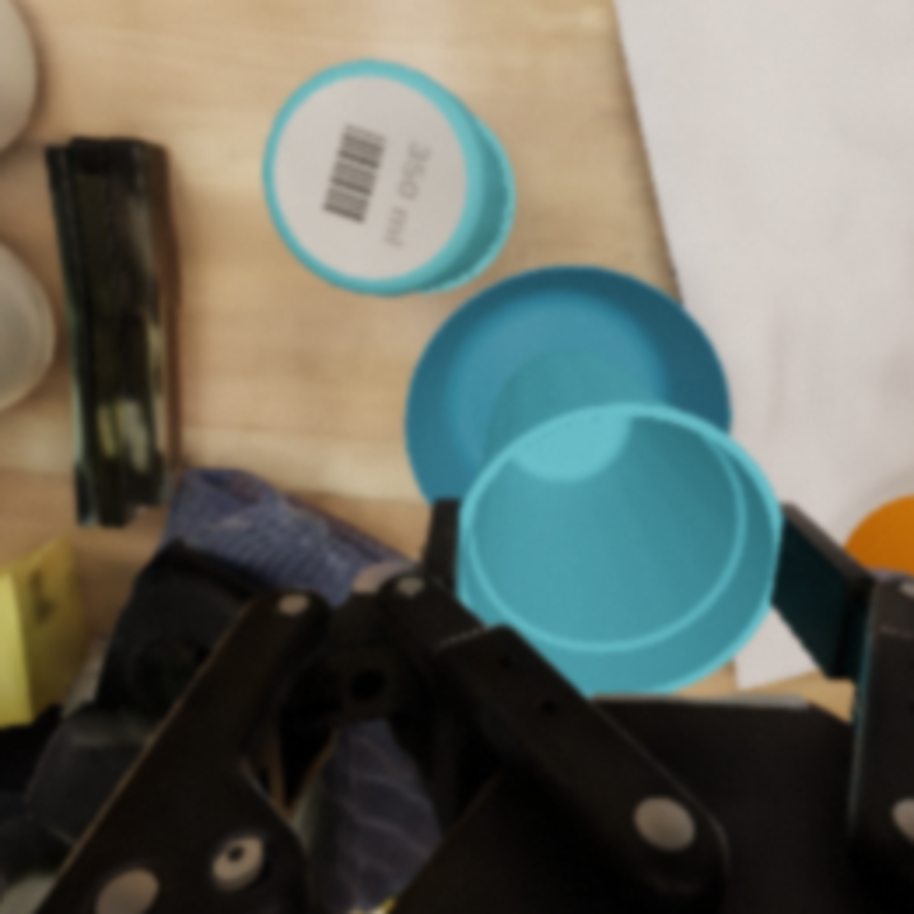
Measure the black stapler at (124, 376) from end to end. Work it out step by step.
Real span ≈ 15.1 cm
Edges: (108, 136), (135, 518)
Span in pixels = √((135 - 108)² + (518 - 136)²) = 383 px
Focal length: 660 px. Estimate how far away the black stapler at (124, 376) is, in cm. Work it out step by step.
Distance from the camera = focal length · real span / span in pixels = 660 · 15.1 / 383 = 26.0 cm
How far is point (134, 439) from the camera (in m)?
0.271
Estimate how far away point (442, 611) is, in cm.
10.4
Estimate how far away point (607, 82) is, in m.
0.255
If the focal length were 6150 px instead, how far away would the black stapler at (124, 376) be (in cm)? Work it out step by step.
Distance from the camera = focal length · real span / span in pixels = 6150 · 15.1 / 383 = 242.5 cm
